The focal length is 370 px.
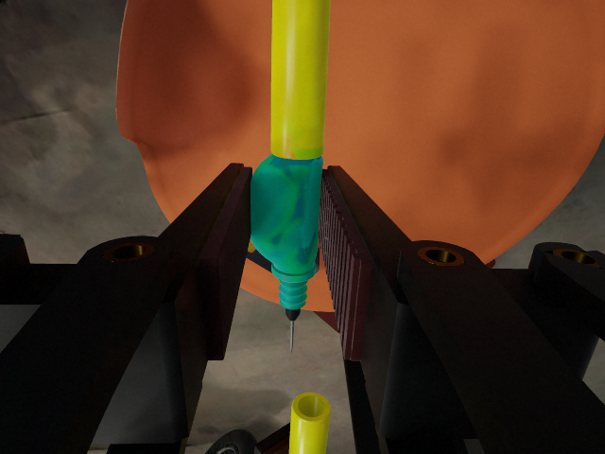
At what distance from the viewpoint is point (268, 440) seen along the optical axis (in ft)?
0.540

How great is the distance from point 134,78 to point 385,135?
0.150m

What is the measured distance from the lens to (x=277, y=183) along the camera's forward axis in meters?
0.112

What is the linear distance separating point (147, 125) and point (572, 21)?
245 millimetres

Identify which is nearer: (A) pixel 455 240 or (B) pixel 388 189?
(B) pixel 388 189

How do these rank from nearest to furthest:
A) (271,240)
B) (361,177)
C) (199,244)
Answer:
(199,244)
(271,240)
(361,177)

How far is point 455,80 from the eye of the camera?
206 mm

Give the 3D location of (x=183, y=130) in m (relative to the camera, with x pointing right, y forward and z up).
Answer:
(-0.072, 0.224, 0.059)

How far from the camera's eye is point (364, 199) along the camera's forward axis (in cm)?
9.0

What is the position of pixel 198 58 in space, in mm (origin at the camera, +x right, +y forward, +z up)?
(-56, 199, 91)

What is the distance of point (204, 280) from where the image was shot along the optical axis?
0.200 feet

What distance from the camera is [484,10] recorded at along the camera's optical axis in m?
0.186

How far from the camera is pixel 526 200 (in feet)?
0.874

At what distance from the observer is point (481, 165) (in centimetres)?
24.2

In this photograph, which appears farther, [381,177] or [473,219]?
[473,219]

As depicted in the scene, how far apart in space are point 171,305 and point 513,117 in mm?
240

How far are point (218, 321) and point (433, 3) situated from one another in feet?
0.631
